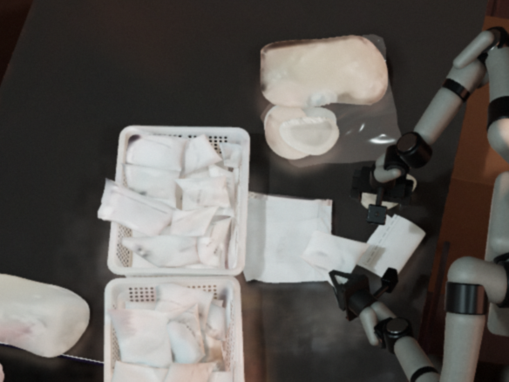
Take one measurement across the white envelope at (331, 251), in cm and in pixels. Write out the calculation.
Actual size ~ 12.2 cm
Edge pixels: (310, 237), (354, 267)
Size in the image = sqrt((354 - 310)**2 + (267 - 237)**2) = 53 px
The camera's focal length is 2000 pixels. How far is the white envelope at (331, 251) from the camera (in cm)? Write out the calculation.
Depth = focal length * actual size / size in the image = 2000 * 12.2 / 53 = 460.4 cm
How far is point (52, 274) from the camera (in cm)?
463.3
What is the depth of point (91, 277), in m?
4.63
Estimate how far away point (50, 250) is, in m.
4.67
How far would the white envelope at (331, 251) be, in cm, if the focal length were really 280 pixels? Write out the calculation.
Depth = focal length * actual size / size in the image = 280 * 12.2 / 53 = 64.5 cm
